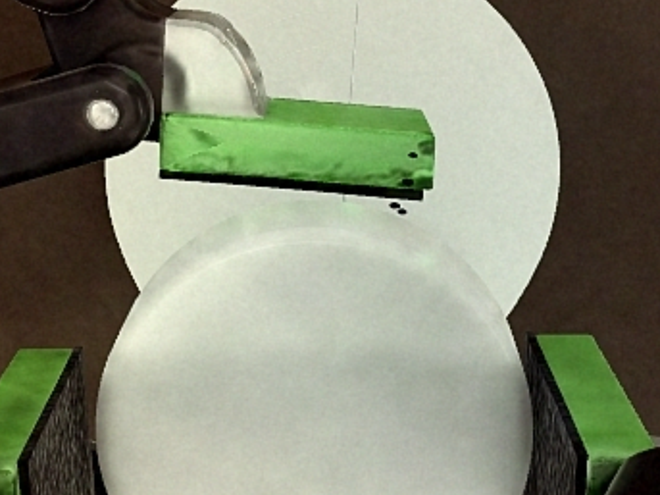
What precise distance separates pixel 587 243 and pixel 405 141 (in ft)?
0.583

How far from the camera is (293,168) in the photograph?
179 millimetres

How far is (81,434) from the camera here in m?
0.161

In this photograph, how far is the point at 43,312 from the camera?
13.88 inches

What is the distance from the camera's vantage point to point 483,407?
0.156m

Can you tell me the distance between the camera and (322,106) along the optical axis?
0.633ft

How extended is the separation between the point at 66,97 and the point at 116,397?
0.042 m

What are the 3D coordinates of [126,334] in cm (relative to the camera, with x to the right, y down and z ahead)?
(-2.4, 1.0, 15.5)

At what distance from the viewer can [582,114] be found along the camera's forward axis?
0.337m

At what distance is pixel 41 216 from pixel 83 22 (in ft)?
0.575

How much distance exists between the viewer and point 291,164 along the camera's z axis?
0.179 metres

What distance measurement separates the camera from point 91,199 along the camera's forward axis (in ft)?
1.128

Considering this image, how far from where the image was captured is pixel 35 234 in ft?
1.138

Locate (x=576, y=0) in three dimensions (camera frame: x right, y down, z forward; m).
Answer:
(0.060, -0.060, 0.330)

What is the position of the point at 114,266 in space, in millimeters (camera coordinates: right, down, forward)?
(-56, 5, 349)
